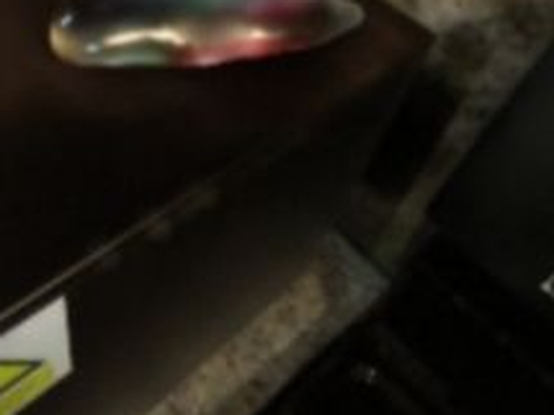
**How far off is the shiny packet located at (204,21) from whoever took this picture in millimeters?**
238mm.

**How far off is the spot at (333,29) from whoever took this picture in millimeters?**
266mm.

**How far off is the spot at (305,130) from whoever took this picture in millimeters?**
249mm.

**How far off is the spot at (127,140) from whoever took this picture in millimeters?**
217mm.

